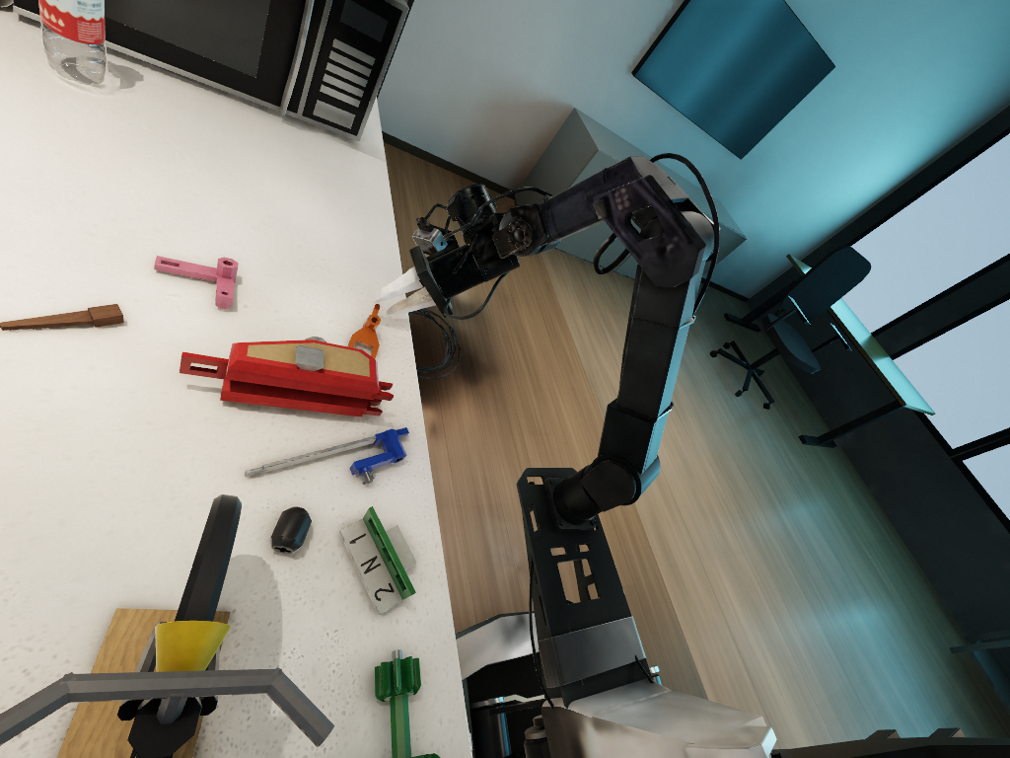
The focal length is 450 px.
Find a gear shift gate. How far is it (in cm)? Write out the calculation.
Position in the image: (390, 576)
Edge pixels: (362, 518), (403, 599)
Apparent size = √((403 - 362)² + (599 - 518)²) = 91 px
Physical size ≈ 9.6 cm
Distance from the camera = focal length · physical size / apparent size = 450 · 9.6 / 91 = 47.5 cm
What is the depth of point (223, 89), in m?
0.775
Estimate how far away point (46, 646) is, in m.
0.335
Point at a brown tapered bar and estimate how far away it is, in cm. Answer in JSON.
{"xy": [108, 312], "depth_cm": 47.2}
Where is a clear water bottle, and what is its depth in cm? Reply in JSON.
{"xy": [82, 48], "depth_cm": 60.0}
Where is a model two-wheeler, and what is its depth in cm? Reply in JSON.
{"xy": [120, 695], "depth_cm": 17.6}
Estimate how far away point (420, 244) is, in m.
0.699
